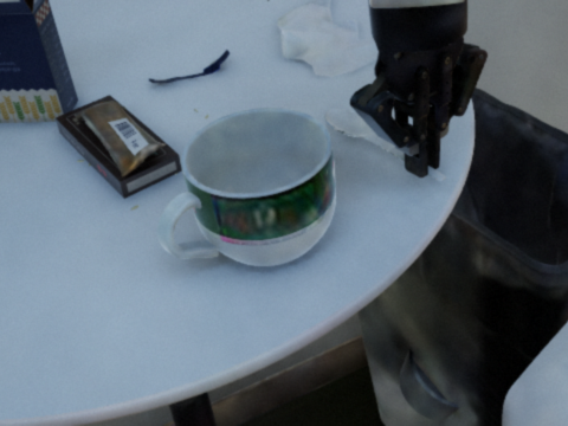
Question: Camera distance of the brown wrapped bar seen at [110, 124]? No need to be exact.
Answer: 0.82 meters

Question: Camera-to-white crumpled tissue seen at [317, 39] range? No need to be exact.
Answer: 0.96 meters

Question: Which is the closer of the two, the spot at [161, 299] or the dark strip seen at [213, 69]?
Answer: The spot at [161, 299]

